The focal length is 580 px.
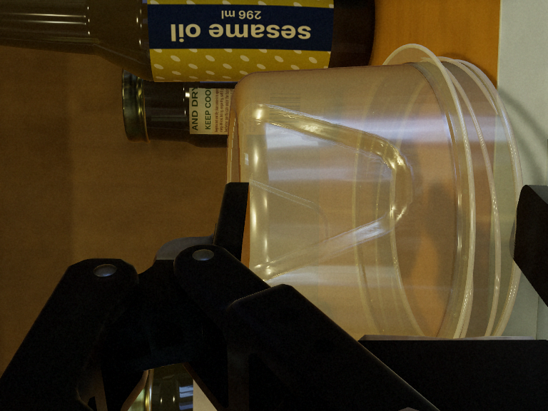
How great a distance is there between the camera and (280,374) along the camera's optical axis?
86 mm

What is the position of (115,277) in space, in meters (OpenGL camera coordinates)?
(-0.030, -0.013, -0.109)

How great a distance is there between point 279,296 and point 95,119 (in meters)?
0.376

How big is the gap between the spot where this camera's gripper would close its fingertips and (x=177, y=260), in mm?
75

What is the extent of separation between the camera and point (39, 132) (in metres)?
0.434

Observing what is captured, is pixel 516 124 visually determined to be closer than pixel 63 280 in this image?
No

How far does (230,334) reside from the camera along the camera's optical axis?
99mm

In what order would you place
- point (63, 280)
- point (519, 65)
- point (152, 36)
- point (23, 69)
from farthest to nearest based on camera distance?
point (23, 69) → point (152, 36) → point (519, 65) → point (63, 280)

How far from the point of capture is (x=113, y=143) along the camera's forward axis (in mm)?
442

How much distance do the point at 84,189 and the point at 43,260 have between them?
0.208 feet

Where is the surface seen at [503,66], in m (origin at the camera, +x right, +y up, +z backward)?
(0.071, 0.043, -0.180)

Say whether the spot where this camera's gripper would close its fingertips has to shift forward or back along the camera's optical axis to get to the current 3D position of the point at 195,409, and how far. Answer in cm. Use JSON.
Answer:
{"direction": "forward", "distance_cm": 15.7}

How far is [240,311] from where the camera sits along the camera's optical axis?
0.094m

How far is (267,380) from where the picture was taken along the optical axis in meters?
0.099

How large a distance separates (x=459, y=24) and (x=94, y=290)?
0.164m

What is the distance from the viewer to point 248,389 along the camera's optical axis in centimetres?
9.8

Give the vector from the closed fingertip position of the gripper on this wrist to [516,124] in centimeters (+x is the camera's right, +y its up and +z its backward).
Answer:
(4.6, 2.5, -1.3)

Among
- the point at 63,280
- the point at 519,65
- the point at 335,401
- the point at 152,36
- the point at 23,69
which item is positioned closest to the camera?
the point at 335,401

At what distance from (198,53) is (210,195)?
0.169m

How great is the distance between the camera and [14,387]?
0.083 m

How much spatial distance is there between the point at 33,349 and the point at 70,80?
1.245 ft

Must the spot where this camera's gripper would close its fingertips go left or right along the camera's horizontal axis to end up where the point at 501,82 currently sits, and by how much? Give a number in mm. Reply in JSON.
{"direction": "right", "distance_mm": 41}

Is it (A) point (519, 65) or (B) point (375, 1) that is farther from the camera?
(B) point (375, 1)

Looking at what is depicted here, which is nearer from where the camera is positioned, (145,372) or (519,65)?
(145,372)

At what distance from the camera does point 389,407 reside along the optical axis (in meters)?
0.075

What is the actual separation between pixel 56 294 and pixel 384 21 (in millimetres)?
239

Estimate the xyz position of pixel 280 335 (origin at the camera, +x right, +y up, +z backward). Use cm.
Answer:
(0.1, -2.0, -8.7)
